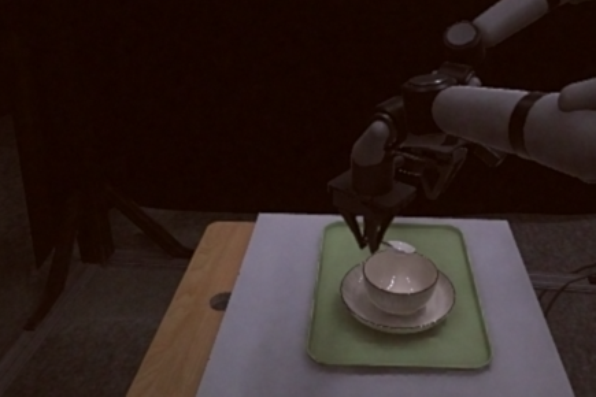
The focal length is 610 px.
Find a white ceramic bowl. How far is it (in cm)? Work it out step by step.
Position in the image: (413, 286)
Opposite edges: (363, 282), (435, 286)
Size in pixels = sqrt((435 - 363)^2 + (286 - 282)^2) = 72 px
Real size ≈ 10.7 cm
Distance from the camera = focal length * real size / size in pixels = 610 * 10.7 / 72 = 90.7 cm
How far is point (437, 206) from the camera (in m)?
2.21
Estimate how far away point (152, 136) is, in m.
2.09
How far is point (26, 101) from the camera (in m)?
1.78
